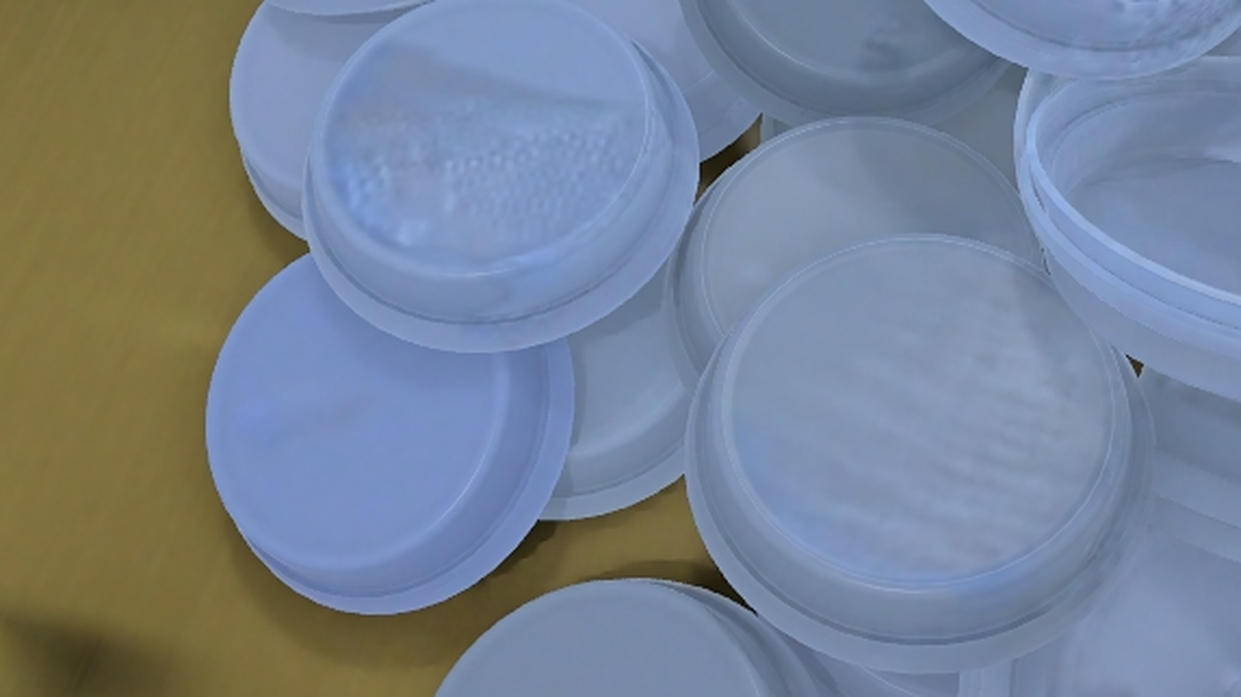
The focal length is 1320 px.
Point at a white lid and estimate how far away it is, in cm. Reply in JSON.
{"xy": [964, 392], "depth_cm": 22.7}
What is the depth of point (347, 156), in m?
0.26
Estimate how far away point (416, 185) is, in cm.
26.0
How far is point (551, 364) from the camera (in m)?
0.27
